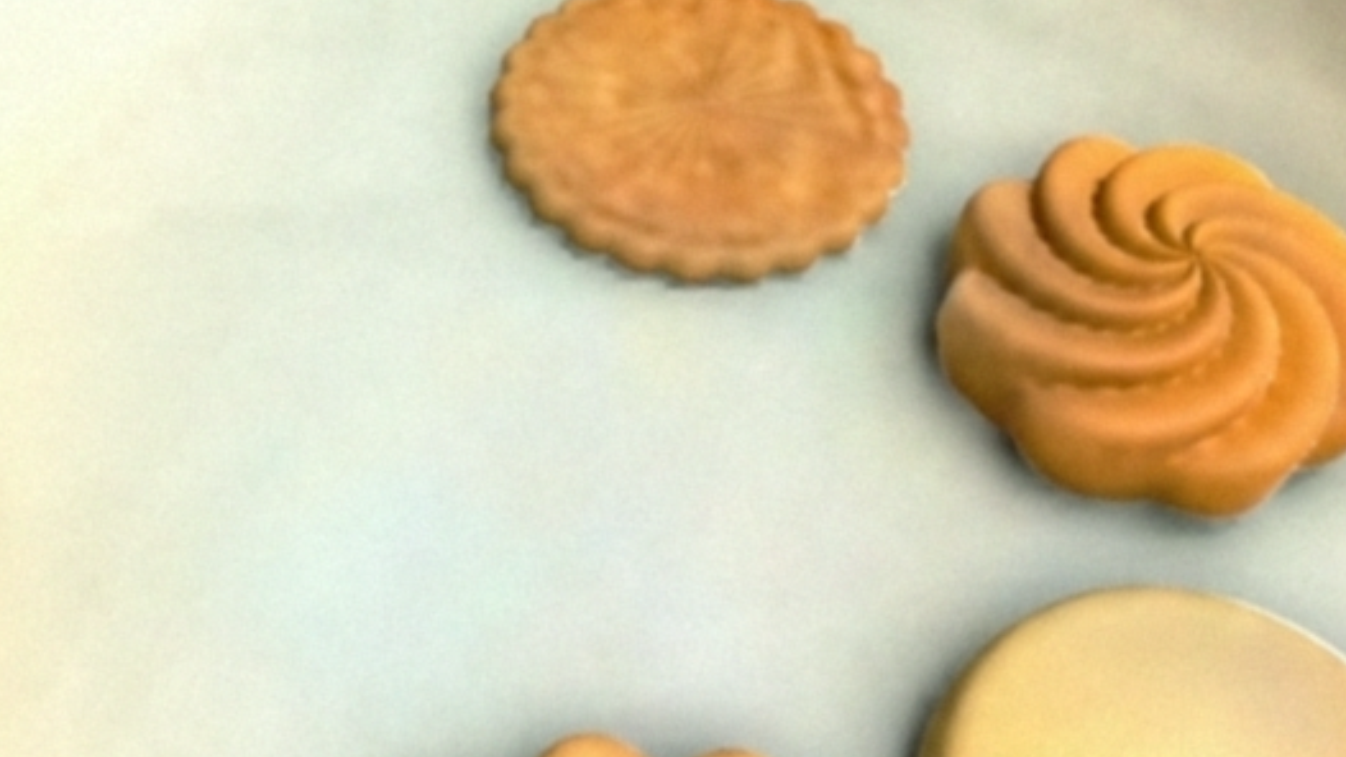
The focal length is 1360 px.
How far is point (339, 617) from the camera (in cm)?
11.1
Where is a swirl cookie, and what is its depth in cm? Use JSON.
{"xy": [1203, 280], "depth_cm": 12.0}
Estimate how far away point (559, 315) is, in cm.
13.0
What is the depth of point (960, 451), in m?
0.124
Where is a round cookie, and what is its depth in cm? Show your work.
Position in the image: (722, 95)
Endpoints: (493, 118), (910, 139)
Span in the image = sqrt((910 - 493)**2 + (139 - 118)**2) = 418 px
Actual span ~ 4.3 cm
Distance from the camera = focal length * actual span / span in the image = 1360 * 4.3 / 418 = 14.0 cm
